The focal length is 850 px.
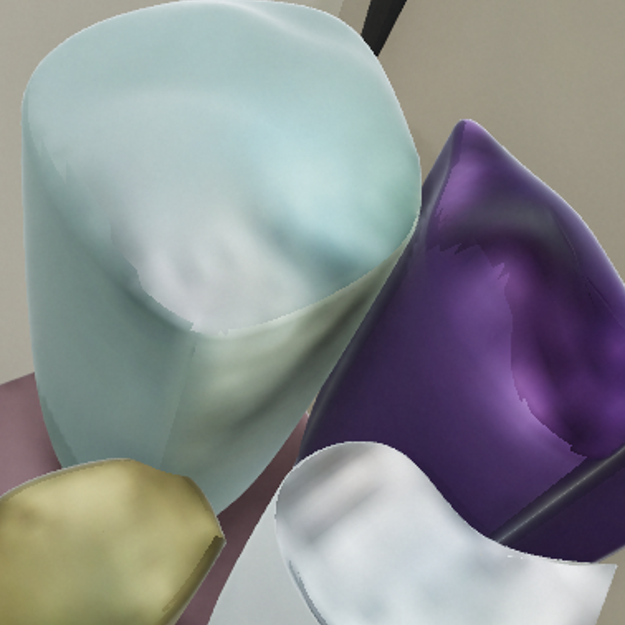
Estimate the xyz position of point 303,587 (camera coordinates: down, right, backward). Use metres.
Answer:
(0.040, -0.001, -0.123)

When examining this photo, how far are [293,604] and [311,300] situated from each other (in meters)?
0.04

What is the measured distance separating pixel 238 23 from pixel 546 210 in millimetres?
61

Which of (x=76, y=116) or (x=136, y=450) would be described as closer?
(x=76, y=116)

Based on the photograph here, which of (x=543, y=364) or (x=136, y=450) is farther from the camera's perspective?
(x=136, y=450)

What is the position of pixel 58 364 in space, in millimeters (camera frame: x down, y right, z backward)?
(10, -49, -162)

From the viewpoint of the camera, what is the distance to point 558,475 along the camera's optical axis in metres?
0.13

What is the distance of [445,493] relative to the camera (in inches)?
5.76

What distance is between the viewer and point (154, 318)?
0.12 meters

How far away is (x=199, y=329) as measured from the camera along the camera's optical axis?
4.82 inches

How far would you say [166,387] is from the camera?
13.6cm

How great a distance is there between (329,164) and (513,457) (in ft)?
0.18

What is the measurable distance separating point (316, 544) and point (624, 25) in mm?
111

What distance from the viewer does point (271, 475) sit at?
247 millimetres

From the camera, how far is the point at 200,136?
128 millimetres

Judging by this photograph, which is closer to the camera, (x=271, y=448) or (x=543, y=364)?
(x=543, y=364)

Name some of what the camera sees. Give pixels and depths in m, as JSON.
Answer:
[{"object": "pale aqua block", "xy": [154, 207], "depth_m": 0.124}, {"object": "white rounded container", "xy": [359, 562], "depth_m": 0.126}]

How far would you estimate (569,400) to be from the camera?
0.12 meters
